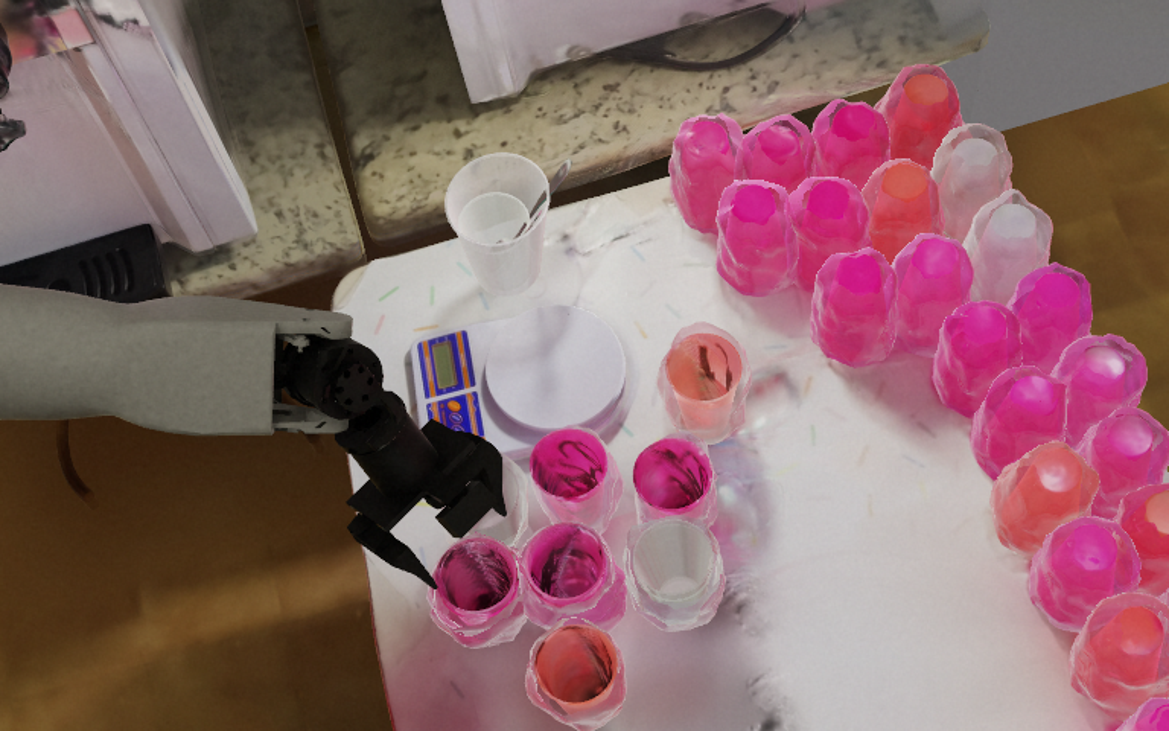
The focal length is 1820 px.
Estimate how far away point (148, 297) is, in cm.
186.0
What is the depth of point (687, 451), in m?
1.722
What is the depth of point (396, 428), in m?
1.434
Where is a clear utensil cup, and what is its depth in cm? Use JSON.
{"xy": [475, 213], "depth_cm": 188.2}
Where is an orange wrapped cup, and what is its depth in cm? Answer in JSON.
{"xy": [713, 363], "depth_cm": 179.3}
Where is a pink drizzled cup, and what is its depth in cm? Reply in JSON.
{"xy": [562, 558], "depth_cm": 171.8}
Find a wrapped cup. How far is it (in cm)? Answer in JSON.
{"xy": [1087, 570], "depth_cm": 161.5}
